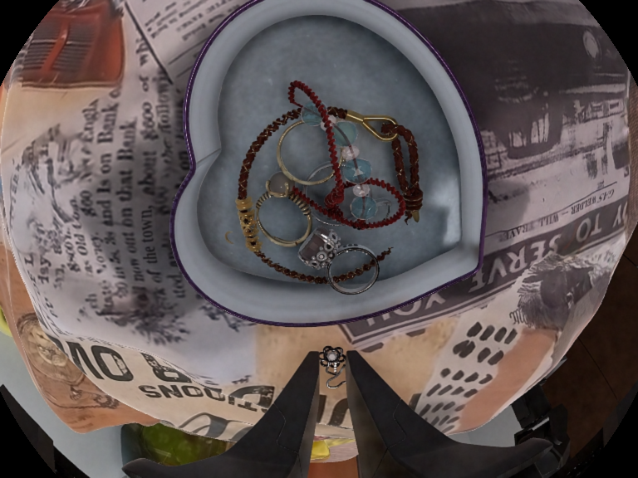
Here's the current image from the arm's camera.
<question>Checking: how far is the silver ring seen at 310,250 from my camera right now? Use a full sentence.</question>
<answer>In this image, the depth of the silver ring seen at 310,250 is roughly 0.077 metres.</answer>
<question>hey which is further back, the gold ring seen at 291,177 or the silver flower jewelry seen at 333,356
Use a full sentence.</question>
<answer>Between the gold ring seen at 291,177 and the silver flower jewelry seen at 333,356, the more distant from the lens is the silver flower jewelry.</answer>
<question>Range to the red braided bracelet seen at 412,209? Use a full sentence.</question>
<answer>The red braided bracelet seen at 412,209 lies at roughly 0.073 metres from the camera.</answer>
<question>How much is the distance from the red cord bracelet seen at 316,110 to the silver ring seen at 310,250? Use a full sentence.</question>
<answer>The distance of the red cord bracelet seen at 316,110 from the silver ring seen at 310,250 is about 0.042 metres.</answer>
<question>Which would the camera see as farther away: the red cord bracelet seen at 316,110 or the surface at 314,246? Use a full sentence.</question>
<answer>Between the red cord bracelet seen at 316,110 and the surface at 314,246, the object deeper in the scene is the surface at 314,246.</answer>
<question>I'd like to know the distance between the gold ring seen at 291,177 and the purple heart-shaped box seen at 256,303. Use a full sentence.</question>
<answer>The 3D distance between the gold ring seen at 291,177 and the purple heart-shaped box seen at 256,303 comes to 0.055 metres.</answer>
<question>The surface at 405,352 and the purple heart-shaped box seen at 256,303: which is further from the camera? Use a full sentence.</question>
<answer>Between the purple heart-shaped box seen at 256,303 and the surface at 405,352, the one that lies farther from the camera is the surface at 405,352.</answer>
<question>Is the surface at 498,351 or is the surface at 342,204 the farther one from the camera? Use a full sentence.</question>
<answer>Given the surface at 498,351 and the surface at 342,204, the farther one from the lens is the surface at 498,351.</answer>
